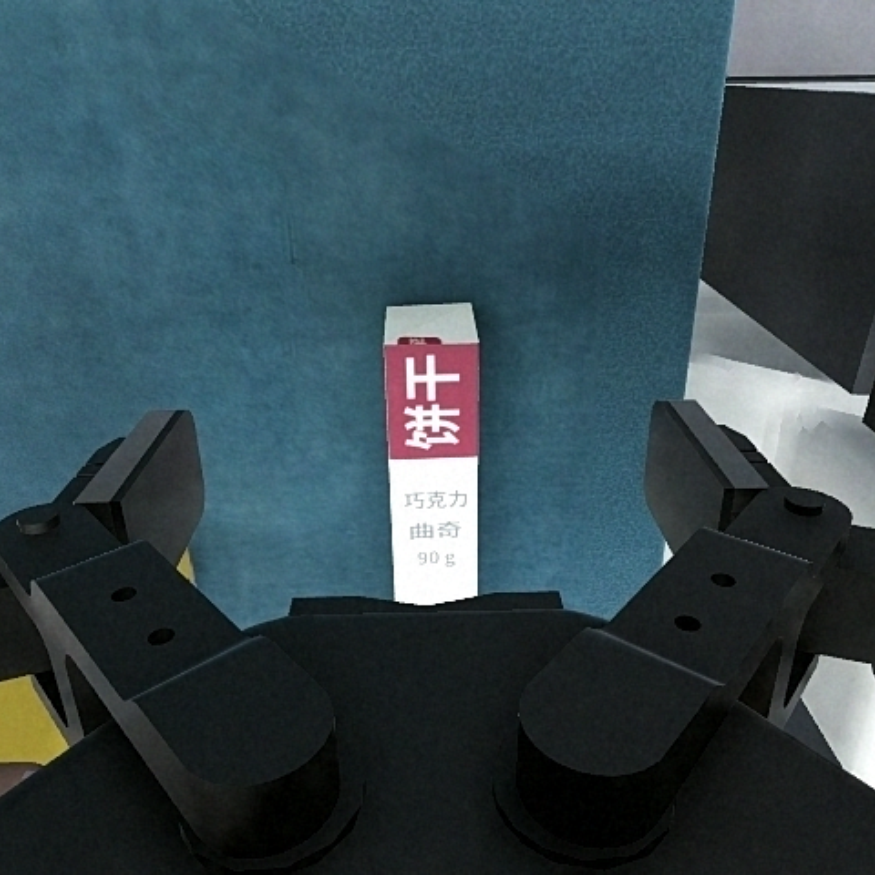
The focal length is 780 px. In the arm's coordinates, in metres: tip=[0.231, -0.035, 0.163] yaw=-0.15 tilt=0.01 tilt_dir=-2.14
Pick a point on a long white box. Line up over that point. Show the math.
Long white box: at (442, 427)
Going straight down, the gripper lands at: (424, 226)
Offset right in the picture ≈ 0.006 m
Offset up in the picture ≈ -0.081 m
Picture right, in the arm's axes = (cos(yaw), sin(yaw)) = (cos(-0.15), sin(-0.15)) = (0.989, -0.149)
Picture up, in the arm's axes = (-sin(yaw), cos(yaw)) = (0.149, 0.989)
Move = offset right × picture right + offset up × picture up = 0.006 × (0.989, -0.149) + (-0.081) × (0.149, 0.989) = (-0.006, -0.081) m
Goal = tip + move = (0.231, -0.035) + (-0.006, -0.081) = (0.225, -0.116) m
Distance to move = √((-0.006)² + (-0.081)²) = 0.081 m
Lined up before the move (within 0.02 m)? 0.081 ≥ 0.02, so no
